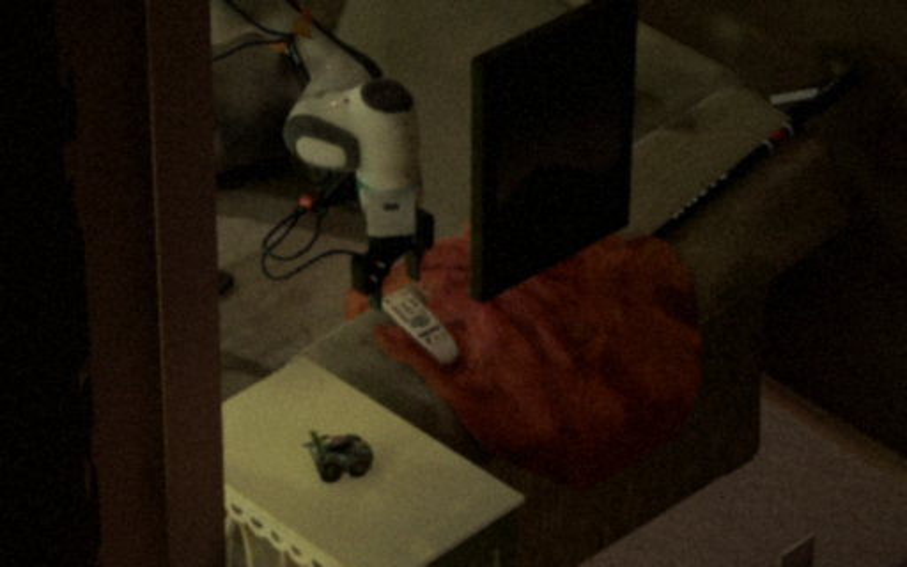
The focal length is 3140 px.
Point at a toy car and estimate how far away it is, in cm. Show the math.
Location: (326, 452)
Opposite edges: (312, 456), (371, 461)
Size in the image = √((371 - 312)² + (461 - 456)²) = 59 px
Physical size ≈ 7.9 cm
Depth = focal length · physical size / size in the image = 3140 · 7.9 / 59 = 420.4 cm
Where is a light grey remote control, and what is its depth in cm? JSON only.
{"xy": [406, 310], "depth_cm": 443.1}
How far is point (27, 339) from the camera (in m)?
3.152
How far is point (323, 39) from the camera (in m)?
4.162
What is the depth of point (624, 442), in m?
4.493
